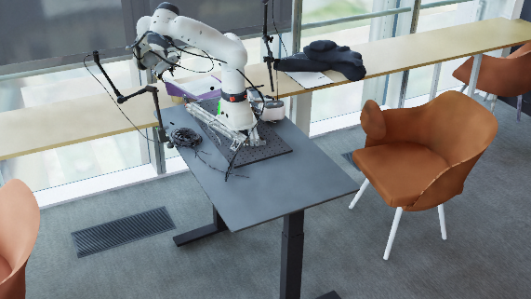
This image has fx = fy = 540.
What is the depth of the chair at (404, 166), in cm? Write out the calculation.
Actual size ≈ 60.6 cm
Edges: (364, 147), (460, 193)
Size in the image = √((460 - 364)² + (193 - 147)²) = 106 px
Depth = focal length × actual size / size in the image = 540 × 60.6 / 106 = 308.7 cm
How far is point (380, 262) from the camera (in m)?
3.040
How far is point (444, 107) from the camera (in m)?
3.166
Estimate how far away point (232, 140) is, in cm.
252.8
